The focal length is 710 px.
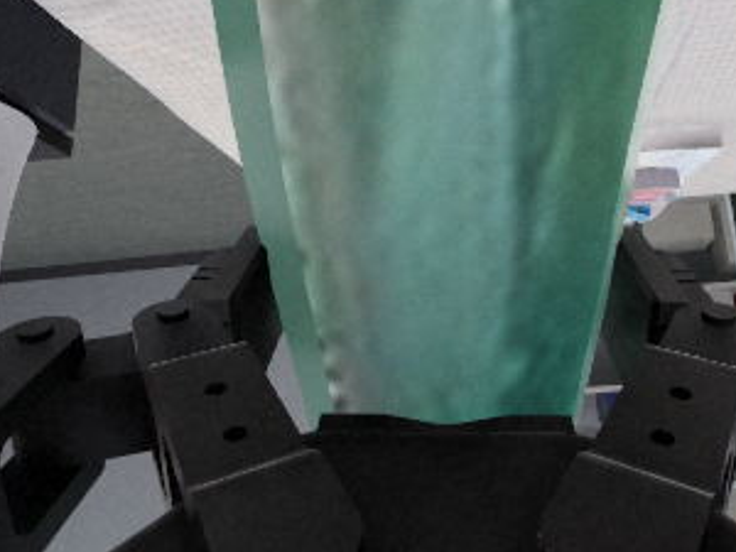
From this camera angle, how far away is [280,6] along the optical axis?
102mm

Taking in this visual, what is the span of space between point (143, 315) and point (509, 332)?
0.186 feet

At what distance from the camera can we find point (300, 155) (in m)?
0.110

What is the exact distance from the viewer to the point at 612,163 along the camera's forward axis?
109mm

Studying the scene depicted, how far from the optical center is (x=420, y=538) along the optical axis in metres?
0.071

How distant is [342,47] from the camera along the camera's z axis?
0.101m

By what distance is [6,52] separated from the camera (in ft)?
1.697

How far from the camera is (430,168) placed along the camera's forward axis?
10.2 centimetres

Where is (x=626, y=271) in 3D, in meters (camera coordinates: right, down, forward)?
(0.047, -0.002, 0.125)

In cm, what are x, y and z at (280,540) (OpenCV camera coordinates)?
(-0.7, 2.1, 6.0)

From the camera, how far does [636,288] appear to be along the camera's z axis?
120mm

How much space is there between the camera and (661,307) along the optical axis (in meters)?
0.112

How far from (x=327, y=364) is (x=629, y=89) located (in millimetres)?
66

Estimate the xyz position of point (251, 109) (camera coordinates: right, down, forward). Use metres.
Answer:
(-0.019, -0.029, 0.120)
